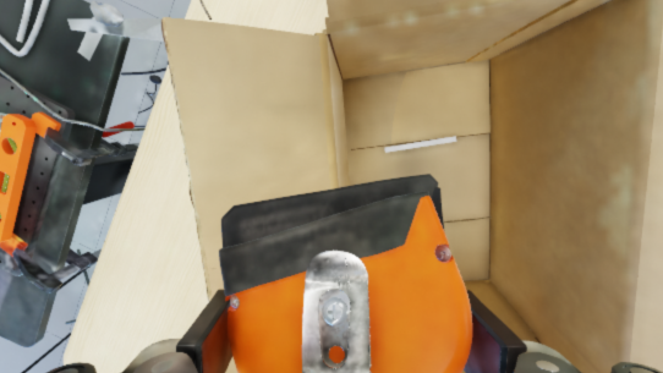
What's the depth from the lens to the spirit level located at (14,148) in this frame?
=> around 18in
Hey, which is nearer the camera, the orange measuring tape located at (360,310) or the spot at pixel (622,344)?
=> the orange measuring tape located at (360,310)
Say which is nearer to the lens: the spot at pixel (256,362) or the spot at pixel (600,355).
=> the spot at pixel (256,362)
